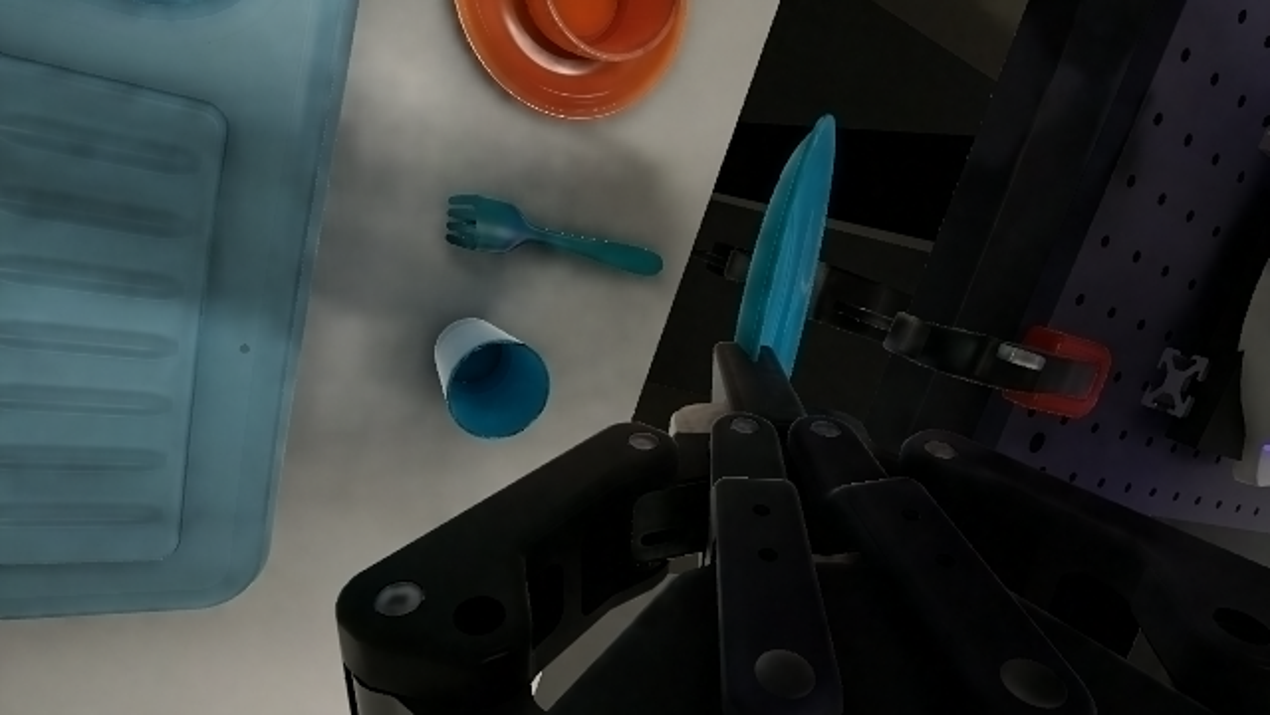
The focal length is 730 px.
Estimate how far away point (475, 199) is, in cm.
30.7
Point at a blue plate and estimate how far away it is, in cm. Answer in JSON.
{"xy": [796, 249], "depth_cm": 23.2}
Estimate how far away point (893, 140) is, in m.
0.516
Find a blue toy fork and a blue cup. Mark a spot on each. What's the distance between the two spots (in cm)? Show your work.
Blue toy fork: at (489, 231), depth ≈ 31.2 cm
Blue cup: at (491, 392), depth ≈ 32.5 cm
Offset in the image plane ≈ 6.9 cm
Depth offset = 32.5 - 31.2 = 1.3 cm
Distance = √(offset in the image plane² + depth offset²) = √(6.9² + 1.3²) = 7.0 cm
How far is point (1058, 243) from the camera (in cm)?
30.6
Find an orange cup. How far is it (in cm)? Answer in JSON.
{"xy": [655, 16], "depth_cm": 29.0}
